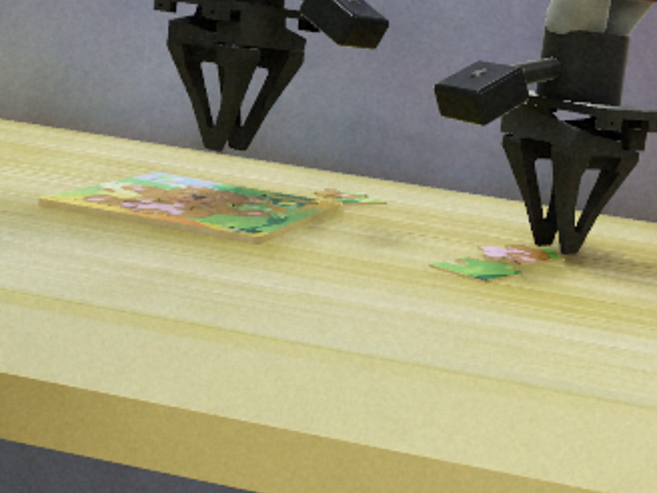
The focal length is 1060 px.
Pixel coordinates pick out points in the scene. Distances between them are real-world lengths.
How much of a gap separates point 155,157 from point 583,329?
50.0cm

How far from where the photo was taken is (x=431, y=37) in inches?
35.83

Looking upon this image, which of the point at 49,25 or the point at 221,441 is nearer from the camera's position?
the point at 221,441

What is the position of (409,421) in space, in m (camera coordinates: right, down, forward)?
(0.029, 0.063, 0.384)

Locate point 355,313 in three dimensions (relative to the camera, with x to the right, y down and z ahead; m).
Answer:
(0.014, 0.032, 0.515)

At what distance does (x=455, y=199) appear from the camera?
0.884 m

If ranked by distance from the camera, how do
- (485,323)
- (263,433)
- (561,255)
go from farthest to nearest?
1. (561,255)
2. (485,323)
3. (263,433)

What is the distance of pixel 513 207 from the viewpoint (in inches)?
34.49

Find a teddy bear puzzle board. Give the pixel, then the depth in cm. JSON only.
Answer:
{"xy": [237, 223], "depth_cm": 67.5}

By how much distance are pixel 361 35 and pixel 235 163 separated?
30.2 cm

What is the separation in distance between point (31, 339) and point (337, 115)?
0.550 m

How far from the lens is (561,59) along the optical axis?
65.4 cm

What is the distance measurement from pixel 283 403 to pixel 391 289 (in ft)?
0.609

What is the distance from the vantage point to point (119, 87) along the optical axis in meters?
1.009

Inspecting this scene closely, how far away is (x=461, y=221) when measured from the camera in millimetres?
786

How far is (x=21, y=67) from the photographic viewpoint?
1.036 m

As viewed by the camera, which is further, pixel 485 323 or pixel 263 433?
pixel 485 323

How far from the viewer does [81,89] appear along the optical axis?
1021 mm
